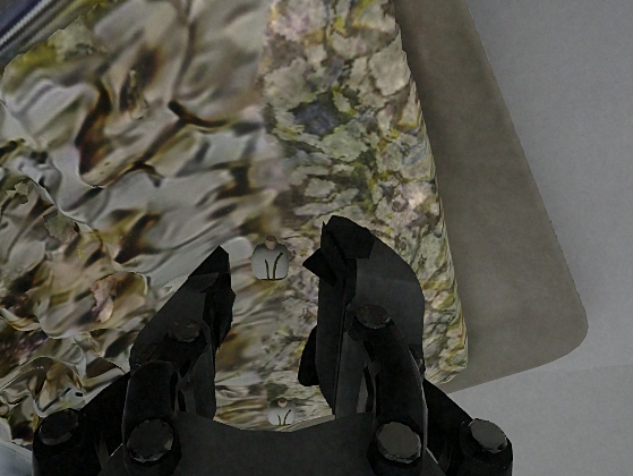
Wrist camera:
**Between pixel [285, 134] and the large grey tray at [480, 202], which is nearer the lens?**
Pixel [285, 134]

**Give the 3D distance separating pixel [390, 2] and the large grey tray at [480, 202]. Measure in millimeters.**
86 millimeters

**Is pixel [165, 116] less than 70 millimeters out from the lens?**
No

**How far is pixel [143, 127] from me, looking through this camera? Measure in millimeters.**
133 millimeters

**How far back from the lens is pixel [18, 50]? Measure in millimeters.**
123 millimeters

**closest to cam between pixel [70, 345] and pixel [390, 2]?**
Pixel [390, 2]

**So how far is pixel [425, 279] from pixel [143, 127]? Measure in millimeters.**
125 millimeters

